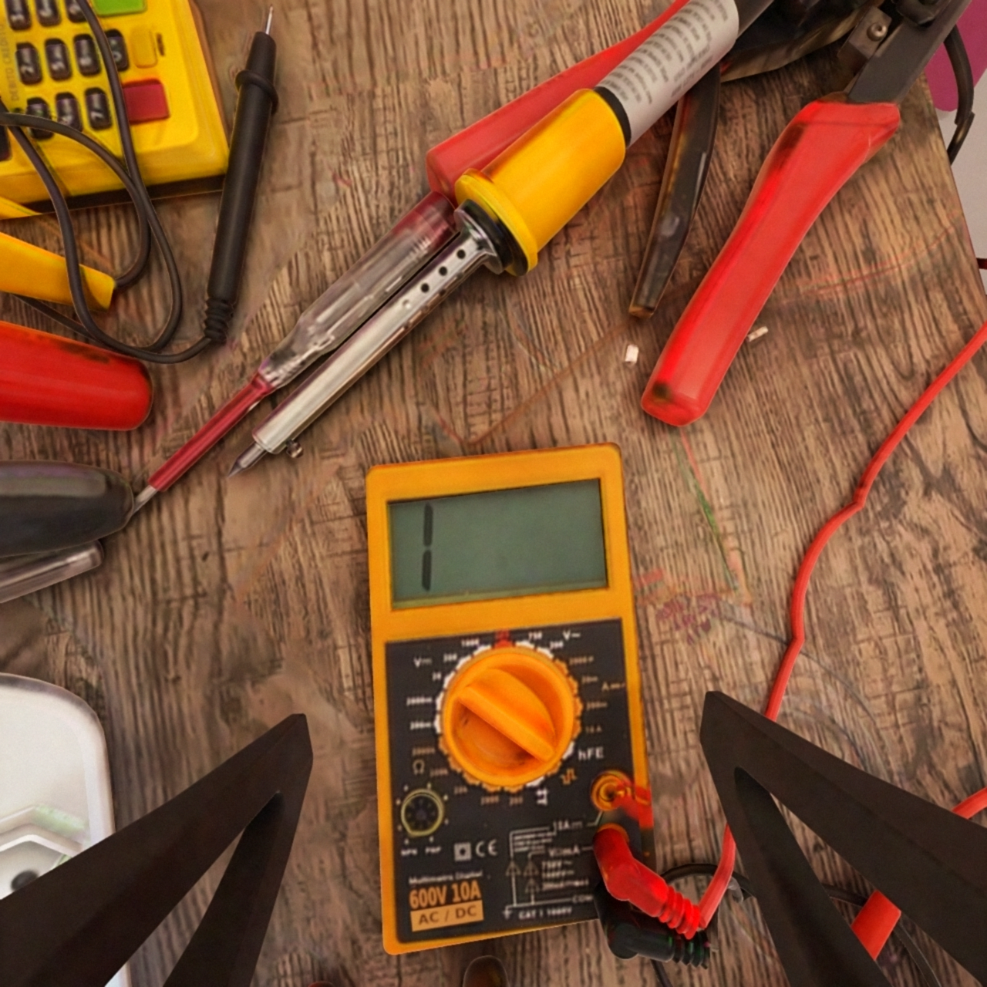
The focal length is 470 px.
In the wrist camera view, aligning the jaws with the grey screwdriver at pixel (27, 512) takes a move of 119 mm left and 41 mm up.
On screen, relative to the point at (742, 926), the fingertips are higher.
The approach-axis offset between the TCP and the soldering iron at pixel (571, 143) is 64 mm.
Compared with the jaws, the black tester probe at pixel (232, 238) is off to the left.
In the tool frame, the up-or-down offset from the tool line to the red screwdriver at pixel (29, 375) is 74 mm up.
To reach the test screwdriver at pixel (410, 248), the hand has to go left.
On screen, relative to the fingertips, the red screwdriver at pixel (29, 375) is higher.
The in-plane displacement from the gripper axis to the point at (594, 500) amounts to 25 mm right and 40 mm up.
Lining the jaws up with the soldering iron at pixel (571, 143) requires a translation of 19 mm right and 132 mm up.
